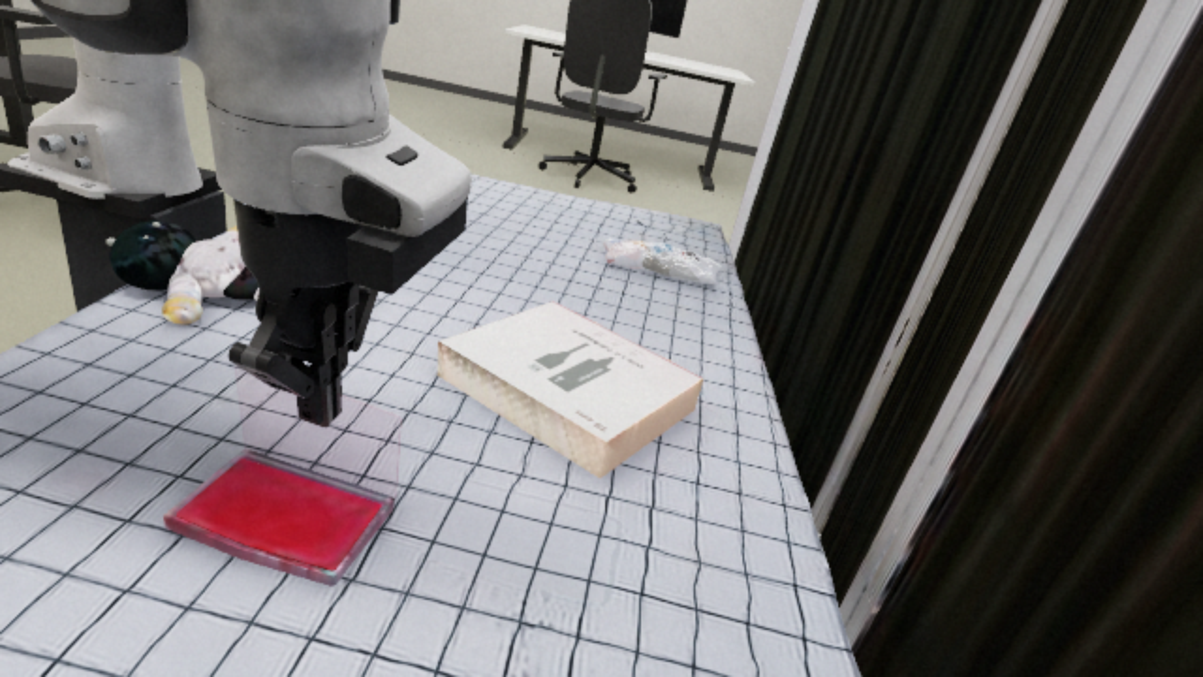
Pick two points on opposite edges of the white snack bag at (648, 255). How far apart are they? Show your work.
Actual span: about 18.5 cm
Edge pixels: (603, 245), (717, 271)
Span in the image = sqrt((717 - 603)^2 + (271 - 245)^2) = 117 px
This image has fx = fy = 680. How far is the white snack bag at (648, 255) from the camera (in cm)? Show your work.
Depth = focal length * actual span / span in the image = 680 * 18.5 / 117 = 107.5 cm
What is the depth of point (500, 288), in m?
0.884
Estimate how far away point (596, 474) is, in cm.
58.0
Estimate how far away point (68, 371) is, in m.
0.571
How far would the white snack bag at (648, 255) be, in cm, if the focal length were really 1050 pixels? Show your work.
Depth = focal length * actual span / span in the image = 1050 * 18.5 / 117 = 166.0 cm
